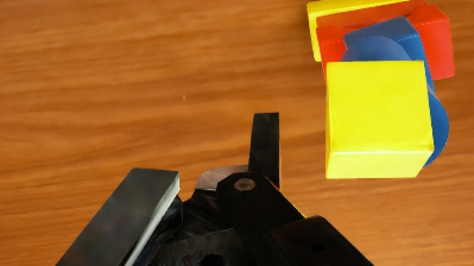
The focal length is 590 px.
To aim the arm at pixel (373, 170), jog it 0.002 metres to the left and 0.015 metres down.
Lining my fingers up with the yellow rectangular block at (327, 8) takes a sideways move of 0.005 metres to the left.
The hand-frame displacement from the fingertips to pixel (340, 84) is 0.014 metres to the left, 0.013 metres up and 0.006 metres forward.
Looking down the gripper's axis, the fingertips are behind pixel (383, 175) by 0.009 metres.
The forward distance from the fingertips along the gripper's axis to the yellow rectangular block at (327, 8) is 0.168 metres.
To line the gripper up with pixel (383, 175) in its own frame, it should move 0.001 metres to the right and 0.019 metres down.
